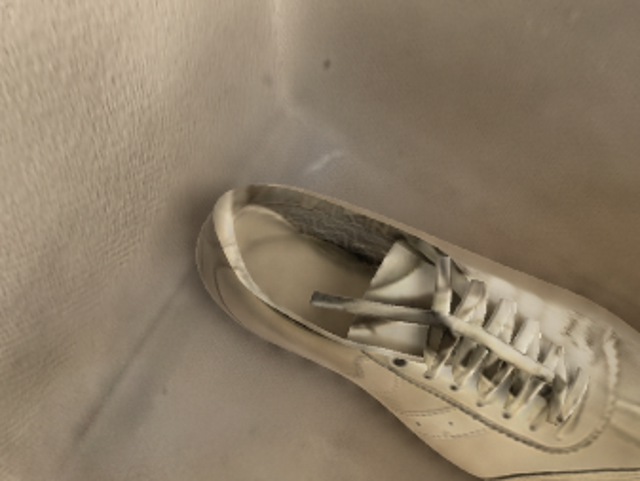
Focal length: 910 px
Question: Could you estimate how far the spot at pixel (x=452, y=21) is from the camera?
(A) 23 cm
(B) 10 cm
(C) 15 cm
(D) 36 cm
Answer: (D) 36 cm

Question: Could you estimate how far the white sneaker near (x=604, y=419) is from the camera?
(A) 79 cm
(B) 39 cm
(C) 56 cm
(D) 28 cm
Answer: (B) 39 cm

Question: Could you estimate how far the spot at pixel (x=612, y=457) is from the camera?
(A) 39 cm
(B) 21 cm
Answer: (A) 39 cm

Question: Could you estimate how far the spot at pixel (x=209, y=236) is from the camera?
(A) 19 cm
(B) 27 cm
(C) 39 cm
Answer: (C) 39 cm

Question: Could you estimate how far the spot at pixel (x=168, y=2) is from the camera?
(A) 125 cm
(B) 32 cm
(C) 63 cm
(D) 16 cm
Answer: (B) 32 cm

